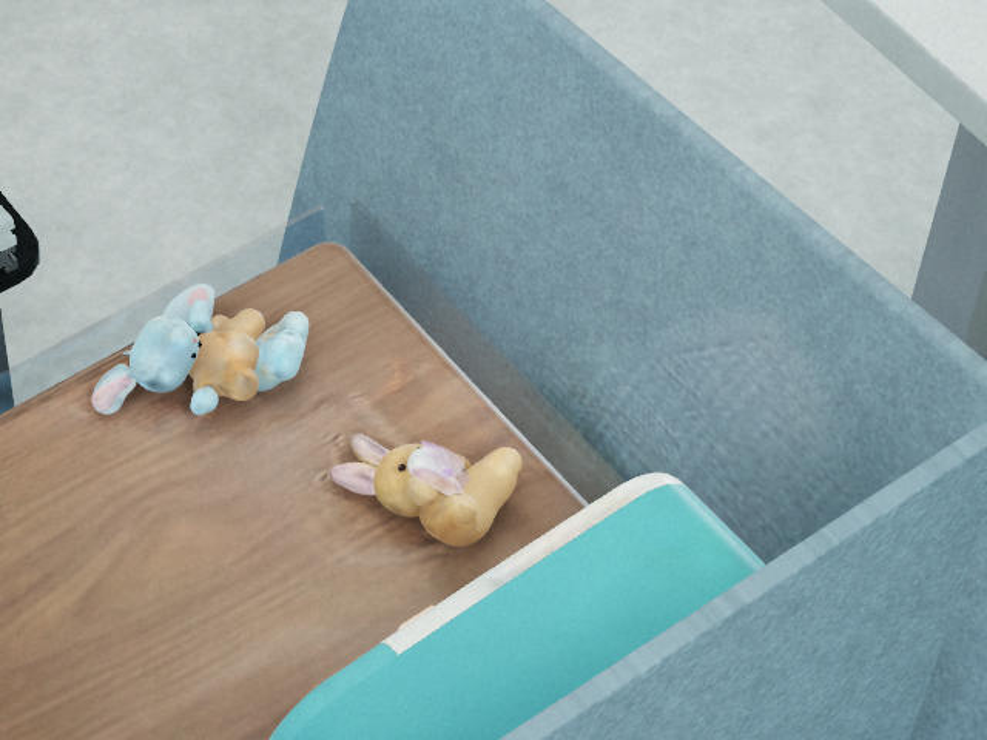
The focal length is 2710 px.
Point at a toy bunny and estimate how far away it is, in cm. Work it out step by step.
Position in the image: (441, 500)
Edge pixels: (339, 484), (507, 498)
Span in the image = sqrt((507 - 339)^2 + (498 - 484)^2) = 169 px
True span ≈ 8.0 cm
Distance = focal length * true span / span in the image = 2710 * 8.0 / 169 = 128.3 cm
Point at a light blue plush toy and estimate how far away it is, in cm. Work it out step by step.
Position in the image: (236, 373)
Edge pixels: (131, 349), (303, 349)
Span in the image = 303 - 131 = 172 px
True span ≈ 8.3 cm
Distance = focal length * true span / span in the image = 2710 * 8.3 / 172 = 130.8 cm
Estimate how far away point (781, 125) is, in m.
2.343
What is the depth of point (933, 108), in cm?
236.5
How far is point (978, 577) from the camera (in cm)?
117.2
